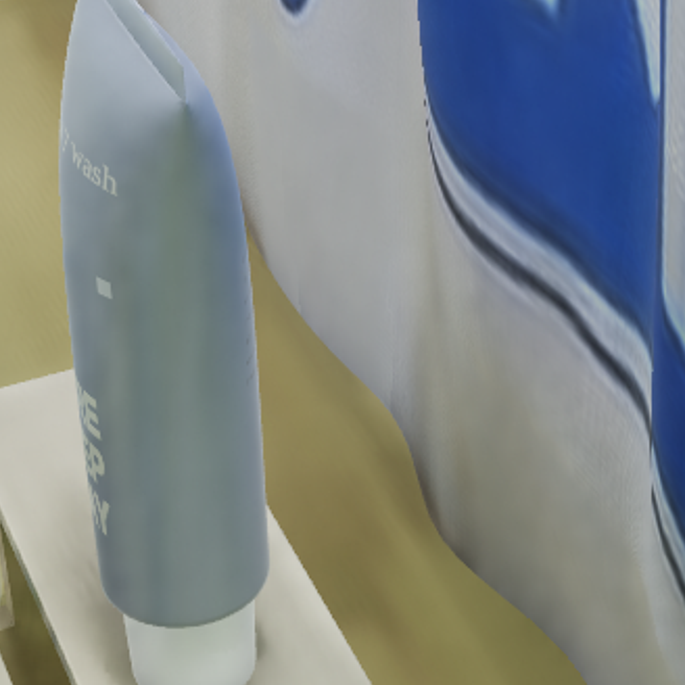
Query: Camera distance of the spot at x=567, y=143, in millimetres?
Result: Roughly 463 millimeters
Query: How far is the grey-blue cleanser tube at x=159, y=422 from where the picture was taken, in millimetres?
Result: Roughly 361 millimeters
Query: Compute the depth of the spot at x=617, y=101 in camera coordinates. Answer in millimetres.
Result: Roughly 441 millimeters
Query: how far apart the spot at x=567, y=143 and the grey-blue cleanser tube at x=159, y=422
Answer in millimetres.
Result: Roughly 137 millimeters
